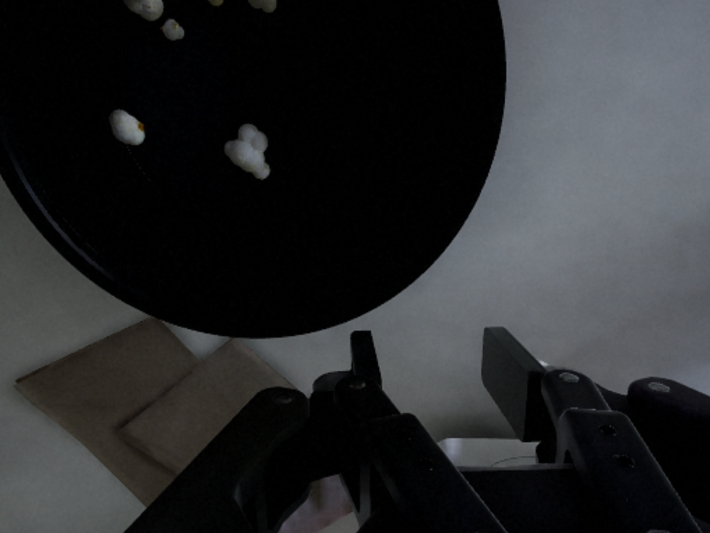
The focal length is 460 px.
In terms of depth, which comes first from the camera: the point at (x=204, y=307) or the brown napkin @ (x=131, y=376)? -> point at (x=204, y=307)
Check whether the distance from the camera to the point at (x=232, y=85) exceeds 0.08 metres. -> Yes
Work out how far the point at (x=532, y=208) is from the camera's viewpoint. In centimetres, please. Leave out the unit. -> 24.2
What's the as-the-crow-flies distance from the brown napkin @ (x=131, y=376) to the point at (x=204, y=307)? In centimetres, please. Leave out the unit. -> 11.1
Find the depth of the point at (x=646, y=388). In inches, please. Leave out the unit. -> 4.6
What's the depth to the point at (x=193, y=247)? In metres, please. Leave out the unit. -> 0.214
